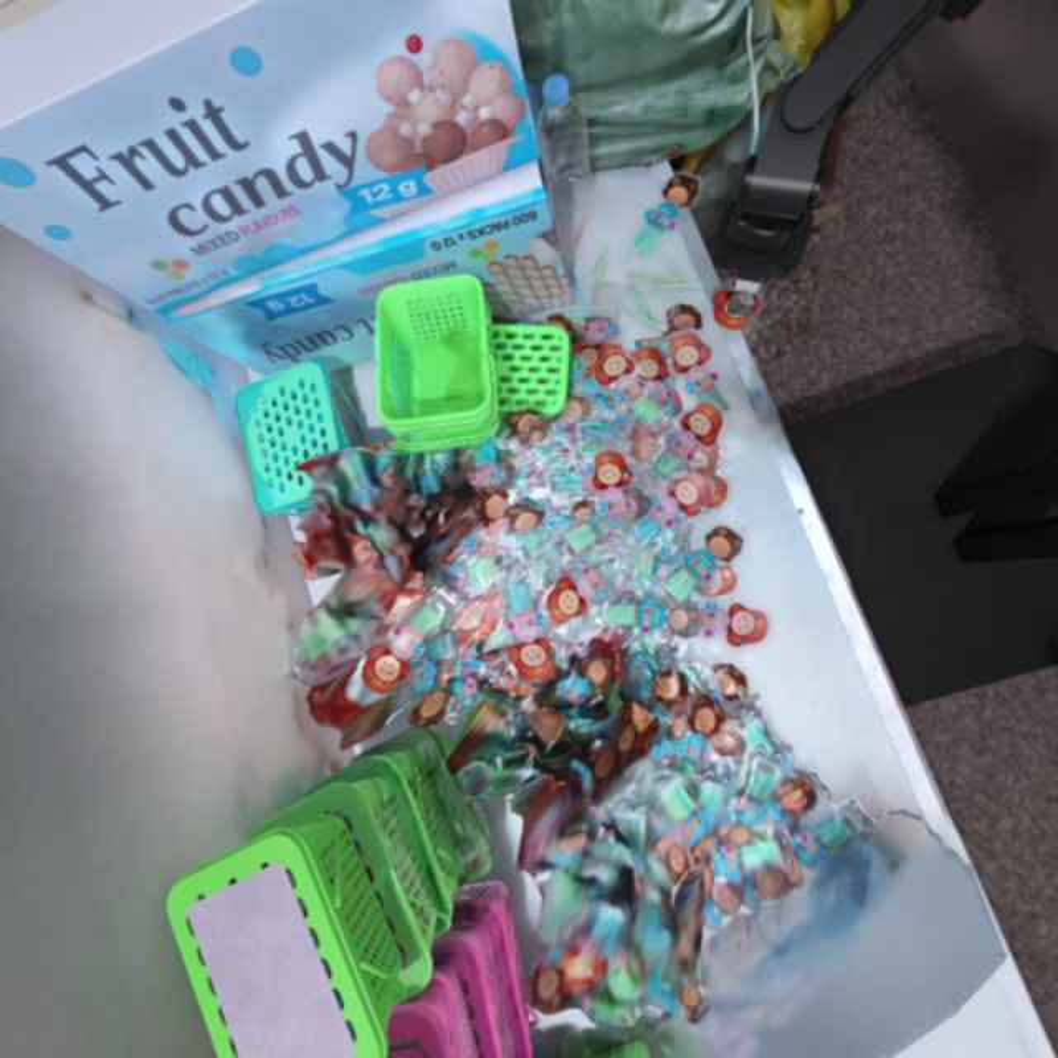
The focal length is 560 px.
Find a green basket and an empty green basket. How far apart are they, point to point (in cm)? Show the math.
Green basket: pixel (392, 875), depth ≈ 53.8 cm
Empty green basket: pixel (460, 364), depth ≈ 78.2 cm
Difference across the image ≈ 56.7 cm
Depth difference = 78.2 − 53.8 = 24.4 cm
Total distance = √(difference across the image² + depth difference²) = √(56.7² + 24.4²) = 61.7 cm
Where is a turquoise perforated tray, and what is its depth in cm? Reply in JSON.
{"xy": [293, 493], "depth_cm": 79.0}
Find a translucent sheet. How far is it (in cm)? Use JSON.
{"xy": [906, 934], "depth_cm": 66.7}
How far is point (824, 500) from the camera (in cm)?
114.8
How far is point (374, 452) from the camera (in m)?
0.76
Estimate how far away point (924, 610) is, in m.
1.10
